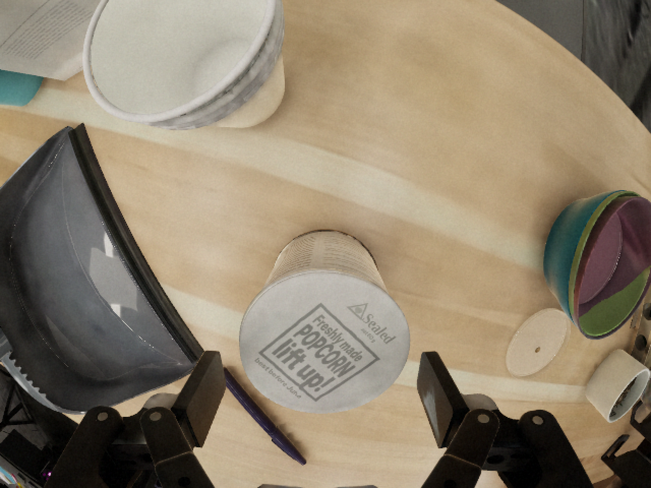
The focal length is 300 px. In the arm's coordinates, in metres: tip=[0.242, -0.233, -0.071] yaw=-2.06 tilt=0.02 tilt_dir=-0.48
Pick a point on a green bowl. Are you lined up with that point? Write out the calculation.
Green bowl: pixel (589, 324)
Going straight down, the gripper lands at: (321, 337)
Offset right in the image ≈ 0.223 m
Offset up in the image ≈ -0.027 m (measured parallel to the ground, though from here the point appears above the landing spot)
Image right, in the arm's axes = (cos(yaw), sin(yaw)) = (cos(-2.06), sin(-2.06)) = (-0.470, -0.883)
Image up, in the arm's axes = (-sin(yaw), cos(yaw)) = (0.883, -0.470)
Move = offset right × image right + offset up × image up = 0.223 × (-0.470, -0.883) + (-0.027) × (0.883, -0.470) = (-0.129, -0.184) m
New position = tip + move = (0.242, -0.233) + (-0.129, -0.184) = (0.113, -0.417) m
Length of the move = √((-0.129)² + (-0.184)²) = 0.225 m
Lined up (within 0.02 m)? 0.225 ≥ 0.02, so no
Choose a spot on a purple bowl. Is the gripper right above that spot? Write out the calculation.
Purple bowl: pixel (612, 247)
Going straight down, the gripper lands at: (321, 337)
Offset right in the image ≈ 0.262 m
Offset up in the image ≈ 0.034 m
Image right, in the arm's axes = (cos(yaw), sin(yaw)) = (cos(-2.06), sin(-2.06)) = (-0.470, -0.883)
Image up, in the arm's axes = (-sin(yaw), cos(yaw)) = (0.883, -0.470)
Move = offset right × image right + offset up × image up = 0.262 × (-0.470, -0.883) + 0.034 × (0.883, -0.470) = (-0.093, -0.247) m
New position = tip + move = (0.242, -0.233) + (-0.093, -0.247) = (0.149, -0.480) m
Length of the move = √((-0.093)² + (-0.247)²) = 0.264 m
Lined up (within 0.02 m)? 0.264 ≥ 0.02, so no
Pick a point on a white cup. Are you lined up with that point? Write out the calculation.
White cup: pixel (613, 378)
Going straight down, the gripper lands at: (321, 337)
Offset right in the image ≈ 0.334 m
Offset up in the image ≈ -0.120 m
Image right, in the arm's axes = (cos(yaw), sin(yaw)) = (cos(-2.06), sin(-2.06)) = (-0.470, -0.883)
Image up, in the arm's axes = (-sin(yaw), cos(yaw)) = (0.883, -0.470)
Move = offset right × image right + offset up × image up = 0.334 × (-0.470, -0.883) + (-0.120) × (0.883, -0.470) = (-0.263, -0.239) m
New position = tip + move = (0.242, -0.233) + (-0.263, -0.239) = (-0.021, -0.472) m
Length of the move = √((-0.263)² + (-0.239)²) = 0.355 m
Lined up (within 0.02 m)? 0.355 ≥ 0.02, so no
